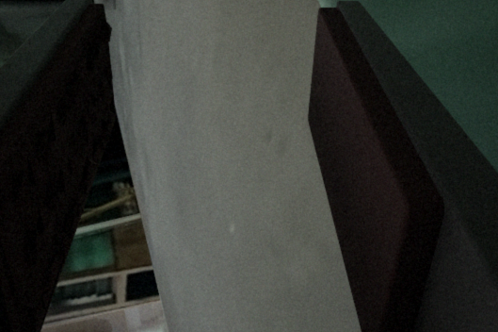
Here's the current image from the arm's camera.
TCP lateral offset to the spot at pixel (457, 0) ... Right: 0.049 m
depth of the spot at pixel (457, 0) ... 0.120 m
